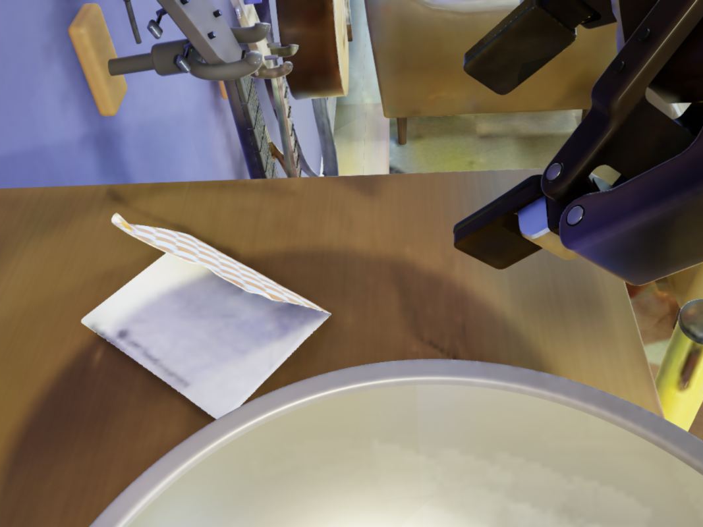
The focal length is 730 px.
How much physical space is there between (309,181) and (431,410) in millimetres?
202

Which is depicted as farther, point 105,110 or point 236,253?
point 105,110

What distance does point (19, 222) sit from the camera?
1.259 ft

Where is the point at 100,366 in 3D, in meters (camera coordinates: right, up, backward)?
(-0.107, -0.044, -0.312)

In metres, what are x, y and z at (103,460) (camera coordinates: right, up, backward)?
(-0.095, -0.075, -0.280)

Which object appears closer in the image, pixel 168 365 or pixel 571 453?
pixel 571 453

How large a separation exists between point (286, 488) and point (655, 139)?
0.141 meters

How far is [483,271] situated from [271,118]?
147.3 cm

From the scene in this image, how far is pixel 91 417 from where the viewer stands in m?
0.294

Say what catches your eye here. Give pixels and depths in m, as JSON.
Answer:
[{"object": "guitar hanger", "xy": [85, 37], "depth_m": 0.713}, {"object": "folded card", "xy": [217, 350], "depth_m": 0.311}, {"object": "yellow post", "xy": [696, 362], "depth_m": 0.881}]

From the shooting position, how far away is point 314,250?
0.351m

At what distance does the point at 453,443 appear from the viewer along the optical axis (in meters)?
0.217

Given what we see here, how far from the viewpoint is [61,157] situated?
2.279 feet

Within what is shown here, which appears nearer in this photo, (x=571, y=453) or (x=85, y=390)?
(x=571, y=453)

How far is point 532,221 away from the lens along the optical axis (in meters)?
0.201

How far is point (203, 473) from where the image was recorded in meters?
0.197

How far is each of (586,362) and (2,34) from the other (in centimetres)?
53.8

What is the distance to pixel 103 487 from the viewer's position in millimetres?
272
